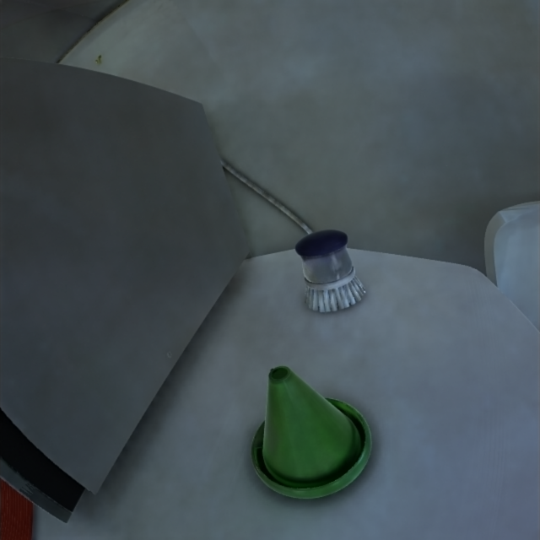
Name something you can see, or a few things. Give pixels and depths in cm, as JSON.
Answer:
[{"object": "scrub brush", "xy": [328, 285], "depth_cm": 26.9}, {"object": "green cone funnel", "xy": [286, 447], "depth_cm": 10.8}]

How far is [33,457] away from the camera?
0.075 metres

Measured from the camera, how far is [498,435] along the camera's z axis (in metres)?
0.091

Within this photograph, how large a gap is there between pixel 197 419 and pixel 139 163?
0.231 m

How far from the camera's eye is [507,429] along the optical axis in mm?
90

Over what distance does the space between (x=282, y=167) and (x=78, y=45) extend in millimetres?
654

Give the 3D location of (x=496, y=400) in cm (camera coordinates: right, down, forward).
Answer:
(14.3, 8.2, 11.1)

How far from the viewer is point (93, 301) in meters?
0.150

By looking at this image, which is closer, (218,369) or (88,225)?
(88,225)

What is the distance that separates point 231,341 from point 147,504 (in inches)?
7.28

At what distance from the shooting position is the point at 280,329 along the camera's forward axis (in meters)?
0.272

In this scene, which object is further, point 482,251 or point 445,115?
point 482,251

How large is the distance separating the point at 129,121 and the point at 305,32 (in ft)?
1.172

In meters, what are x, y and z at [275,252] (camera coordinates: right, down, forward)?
(0.011, -0.034, 0.523)

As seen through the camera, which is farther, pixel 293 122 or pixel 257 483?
pixel 293 122

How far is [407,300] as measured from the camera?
0.806 feet

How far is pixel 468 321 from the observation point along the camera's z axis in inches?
7.28

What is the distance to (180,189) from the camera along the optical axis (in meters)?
0.286
